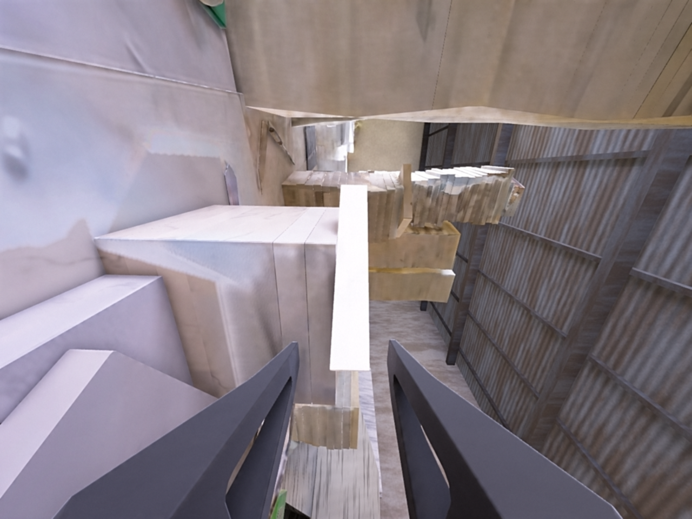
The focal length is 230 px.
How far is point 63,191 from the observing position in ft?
0.31

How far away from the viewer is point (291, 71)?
0.24 meters

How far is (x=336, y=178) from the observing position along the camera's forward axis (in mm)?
427

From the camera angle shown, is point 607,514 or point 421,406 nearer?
point 607,514

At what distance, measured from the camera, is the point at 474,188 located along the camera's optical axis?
1.640 ft

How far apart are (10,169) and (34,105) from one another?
0.088 ft

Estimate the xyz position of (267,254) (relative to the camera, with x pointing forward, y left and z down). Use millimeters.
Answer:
(106, 37, -2)

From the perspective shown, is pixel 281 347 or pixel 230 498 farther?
pixel 281 347

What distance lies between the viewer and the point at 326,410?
0.40m

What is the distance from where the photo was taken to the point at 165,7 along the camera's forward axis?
0.14 m

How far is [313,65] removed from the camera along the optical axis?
0.773ft

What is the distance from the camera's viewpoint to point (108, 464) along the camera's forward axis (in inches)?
2.93

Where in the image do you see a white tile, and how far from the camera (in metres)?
(352, 319), 0.094 metres

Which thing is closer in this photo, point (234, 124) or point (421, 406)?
point (421, 406)

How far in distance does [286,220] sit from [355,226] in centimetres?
5.4

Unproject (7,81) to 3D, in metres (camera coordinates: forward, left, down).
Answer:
(0.079, 0.117, -0.061)

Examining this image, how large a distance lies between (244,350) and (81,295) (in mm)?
71
